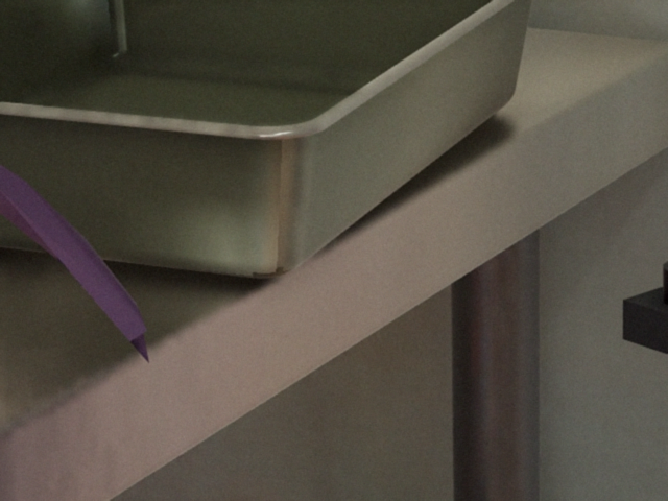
How far from the camera would you say the surface at (478, 301) is? (Unit: millimeters)
That's 1101 mm.

How far from the camera would you say the surface at (426, 279) is? (Unit: millimeters)
That's 901 mm.

How far from the camera would you say the surface at (482, 415) is? (Unit: millimeters)
That's 1116 mm.

How far from the camera would you say the surface at (503, 256) is? (Unit: millimeters)
That's 1093 mm.

How far from the camera would you say the surface at (120, 228) is? (Unit: millimeters)
That's 810 mm.

How far from the camera would you say the surface at (166, 47) is? (Unit: millimeters)
That's 1052 mm.

